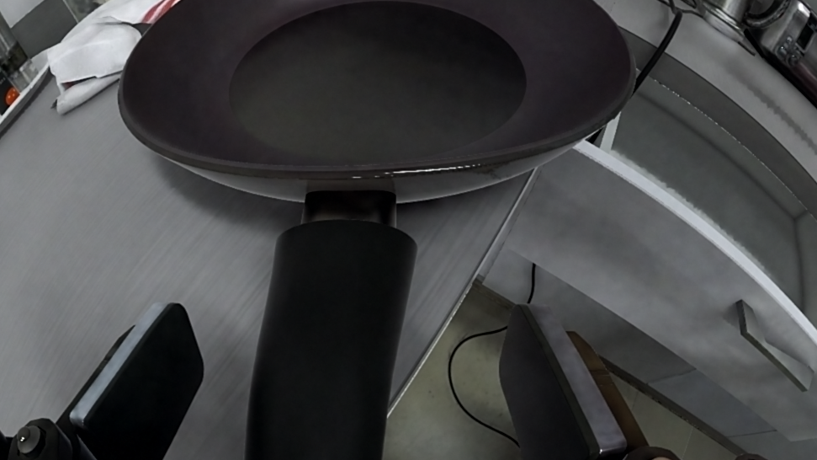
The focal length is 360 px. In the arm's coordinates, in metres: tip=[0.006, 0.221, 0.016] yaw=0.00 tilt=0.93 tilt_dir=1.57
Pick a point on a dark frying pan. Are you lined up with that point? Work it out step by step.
Dark frying pan: at (263, 61)
Spot straight below the gripper: (355, 341)
Gap right in the image ~ -0.083 m
Gap up in the image ~ 0.204 m
Image right, in the arm's axes = (cos(yaw), sin(yaw)) = (cos(0.00), sin(0.00)) = (1.000, 0.000)
Image up, in the arm's axes = (-sin(yaw), cos(yaw)) = (0.000, 1.000)
Move = gap right * image right + gap up * image up = -0.083 * (1.000, 0.000) + 0.204 * (0.000, 1.000) = (-0.083, 0.204) m
Target = tip + move = (0.006, 0.221) + (-0.083, 0.204) = (-0.077, 0.425) m
Length of the move = sqrt((-0.083)**2 + 0.204**2) = 0.220 m
Lined up (within 0.02 m)? 0.220 >= 0.02, so no
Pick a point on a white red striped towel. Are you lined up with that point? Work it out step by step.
White red striped towel: at (66, 62)
Spot straight below the gripper: (355, 341)
Gap right in the image ~ -0.300 m
Gap up in the image ~ 0.239 m
Image right, in the arm's axes = (cos(yaw), sin(yaw)) = (cos(0.00), sin(0.00)) = (1.000, 0.000)
Image up, in the arm's axes = (-sin(yaw), cos(yaw)) = (0.000, 1.000)
Move = gap right * image right + gap up * image up = -0.300 * (1.000, 0.000) + 0.239 * (0.000, 1.000) = (-0.300, 0.239) m
Target = tip + move = (0.006, 0.221) + (-0.300, 0.239) = (-0.294, 0.460) m
Length of the move = sqrt((-0.300)**2 + 0.239**2) = 0.384 m
Lined up (within 0.02 m)? 0.384 >= 0.02, so no
